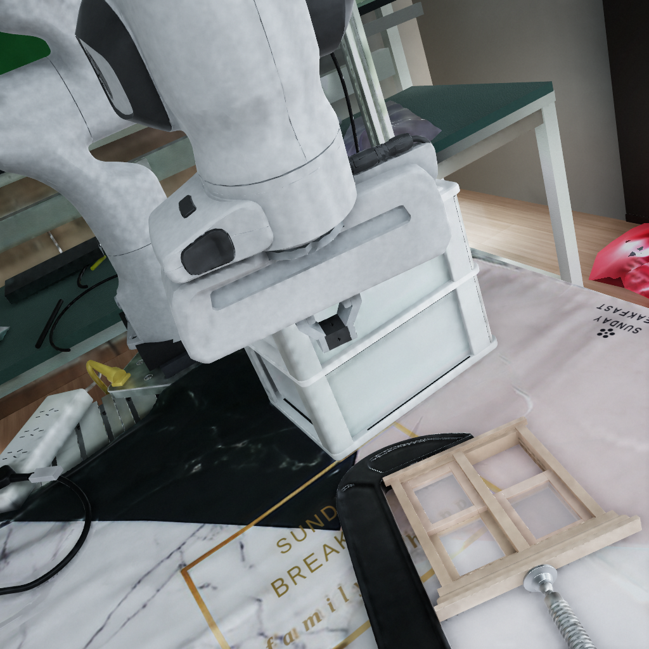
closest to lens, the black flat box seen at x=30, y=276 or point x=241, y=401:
Point x=241, y=401.
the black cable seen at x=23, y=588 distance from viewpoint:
612 mm.
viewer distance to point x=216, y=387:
807 mm.
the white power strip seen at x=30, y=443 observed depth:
821 mm.
